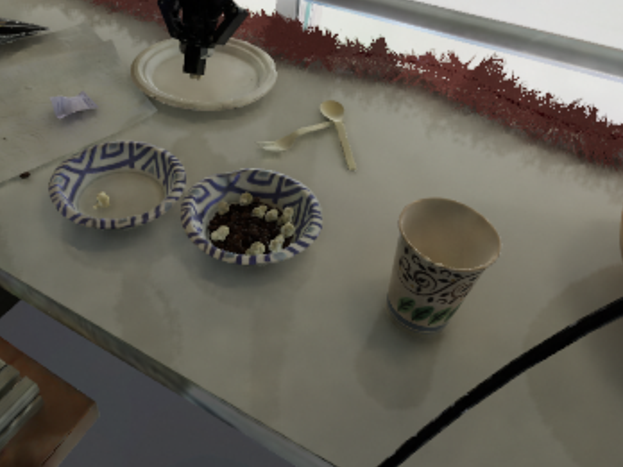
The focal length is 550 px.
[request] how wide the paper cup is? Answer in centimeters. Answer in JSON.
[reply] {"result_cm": 7.3}
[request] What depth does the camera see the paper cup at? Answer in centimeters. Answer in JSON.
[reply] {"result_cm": 45.4}
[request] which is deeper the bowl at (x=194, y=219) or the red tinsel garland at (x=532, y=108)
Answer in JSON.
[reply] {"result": "red tinsel garland"}
